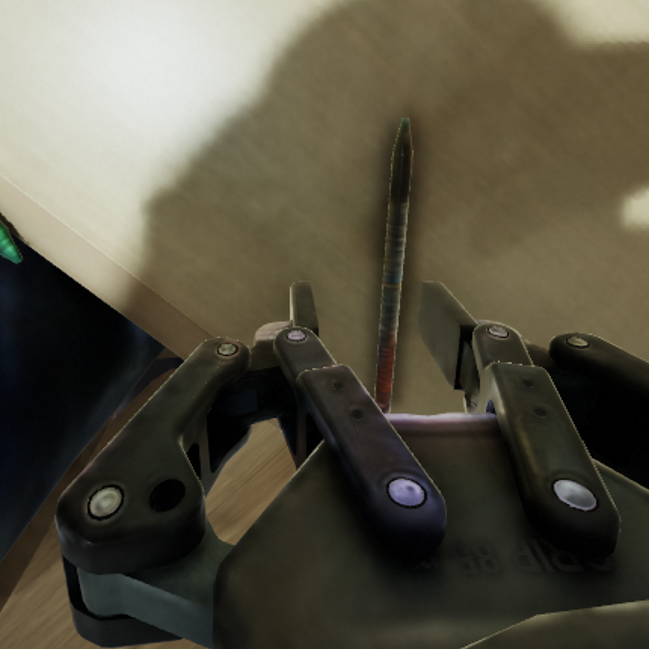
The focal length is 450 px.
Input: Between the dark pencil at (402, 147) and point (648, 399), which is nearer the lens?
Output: Point (648, 399).
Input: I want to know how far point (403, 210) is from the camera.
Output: 175 millimeters.
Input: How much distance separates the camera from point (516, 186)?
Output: 182 millimeters.
